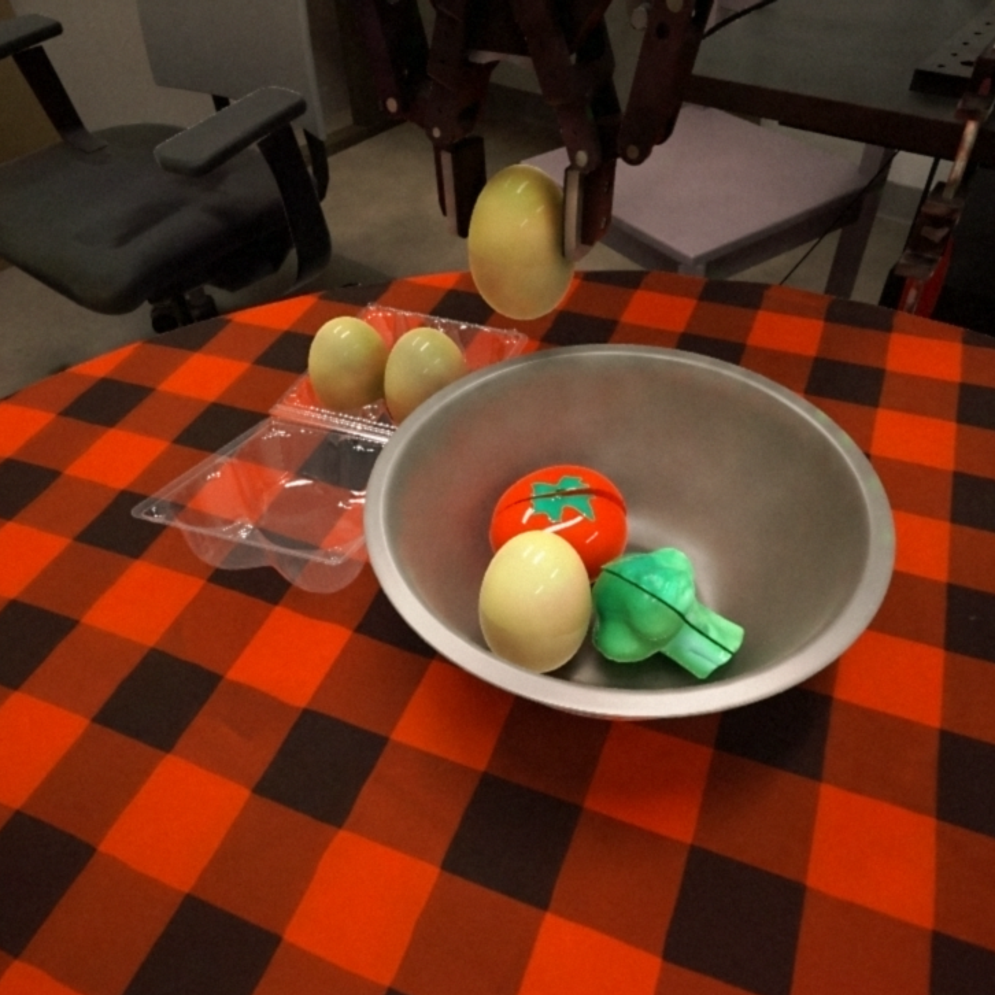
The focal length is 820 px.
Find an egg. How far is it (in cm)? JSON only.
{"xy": [514, 204], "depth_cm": 31.7}
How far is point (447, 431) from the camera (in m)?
0.361
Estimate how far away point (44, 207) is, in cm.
131.6
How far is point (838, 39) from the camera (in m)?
0.594
